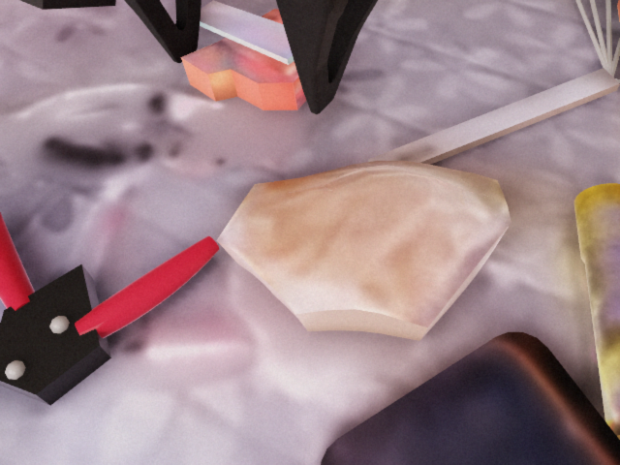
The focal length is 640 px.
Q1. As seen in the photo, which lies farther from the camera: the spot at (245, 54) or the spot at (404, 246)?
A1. The spot at (245, 54), it's more distant.

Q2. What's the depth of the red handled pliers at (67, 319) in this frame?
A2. I'd estimate 22.6 centimetres.

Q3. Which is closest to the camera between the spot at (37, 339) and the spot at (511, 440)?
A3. That's the spot at (511, 440).

